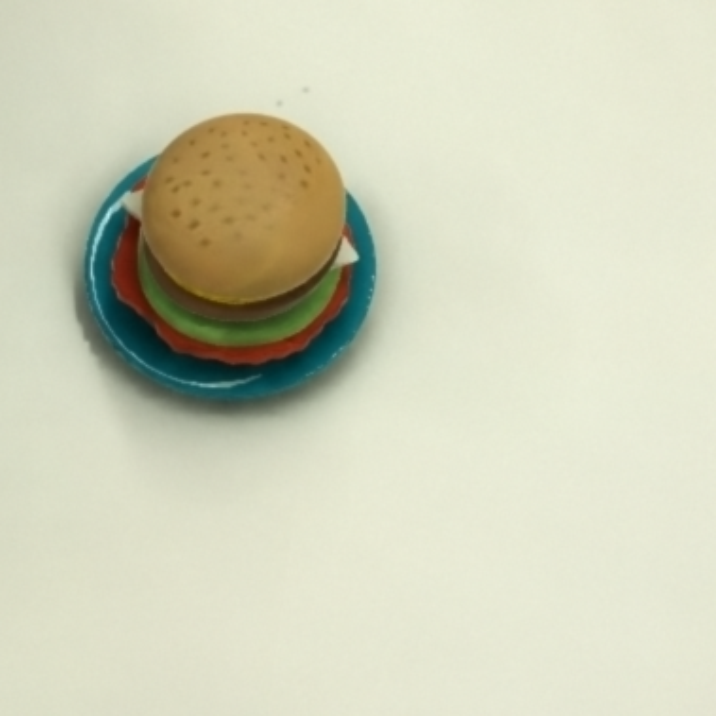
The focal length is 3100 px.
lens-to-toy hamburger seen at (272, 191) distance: 38.7 in.
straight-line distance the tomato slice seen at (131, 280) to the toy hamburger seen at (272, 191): 2.5 in.
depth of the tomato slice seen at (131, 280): 40.1 in.
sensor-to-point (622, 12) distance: 43.4 in.
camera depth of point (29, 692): 38.8 in.
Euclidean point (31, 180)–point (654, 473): 9.3 in.
